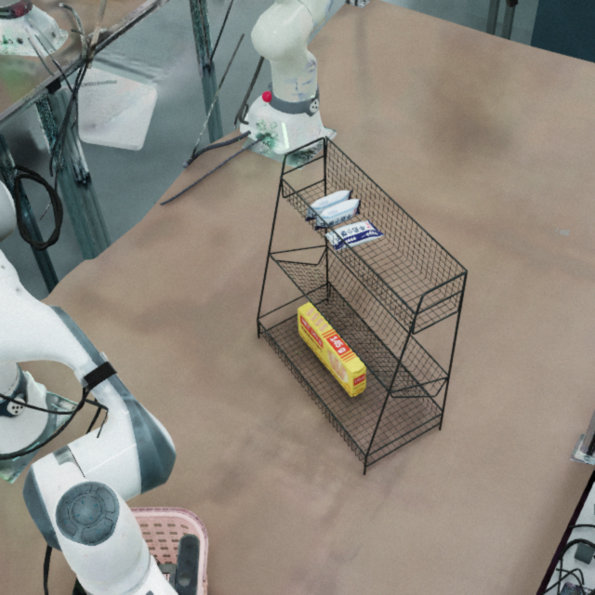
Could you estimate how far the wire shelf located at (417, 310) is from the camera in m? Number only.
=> 1.31
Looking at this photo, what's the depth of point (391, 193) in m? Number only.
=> 2.09
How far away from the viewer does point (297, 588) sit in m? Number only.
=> 1.47
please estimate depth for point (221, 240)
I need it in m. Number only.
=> 2.01
